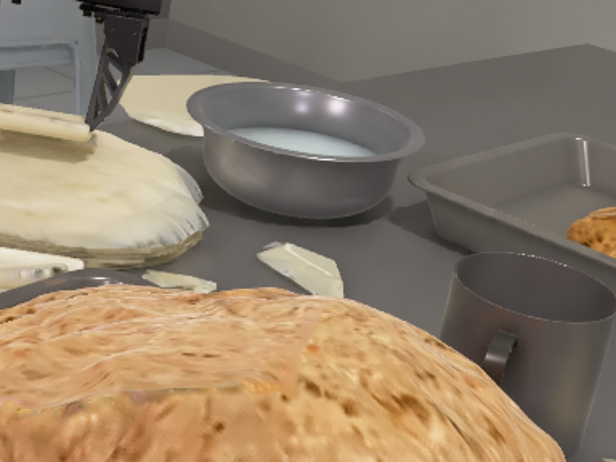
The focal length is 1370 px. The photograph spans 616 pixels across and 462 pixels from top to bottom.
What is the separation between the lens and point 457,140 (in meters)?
1.316

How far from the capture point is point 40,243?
874mm

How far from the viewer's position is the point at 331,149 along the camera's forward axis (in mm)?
1113

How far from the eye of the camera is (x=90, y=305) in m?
0.558

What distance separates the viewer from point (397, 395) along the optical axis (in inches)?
18.91

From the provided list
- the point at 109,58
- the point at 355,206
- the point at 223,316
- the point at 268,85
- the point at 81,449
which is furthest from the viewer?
the point at 268,85

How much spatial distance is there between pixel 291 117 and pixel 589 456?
468 mm

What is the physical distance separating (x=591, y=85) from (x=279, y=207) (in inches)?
28.31

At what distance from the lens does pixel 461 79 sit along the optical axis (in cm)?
154.7

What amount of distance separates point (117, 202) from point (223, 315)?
1.315 ft

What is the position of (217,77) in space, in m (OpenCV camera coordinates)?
(-0.090, -0.152, 1.357)

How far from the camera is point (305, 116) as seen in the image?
1.146 m

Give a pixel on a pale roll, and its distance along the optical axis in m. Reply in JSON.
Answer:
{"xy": [20, 114], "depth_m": 0.948}

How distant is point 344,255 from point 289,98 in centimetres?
20.4

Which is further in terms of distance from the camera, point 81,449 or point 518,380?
point 518,380

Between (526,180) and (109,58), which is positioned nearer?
(109,58)

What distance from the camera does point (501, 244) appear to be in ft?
3.341

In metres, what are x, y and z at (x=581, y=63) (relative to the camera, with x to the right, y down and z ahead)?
(0.346, -0.212, 1.732)
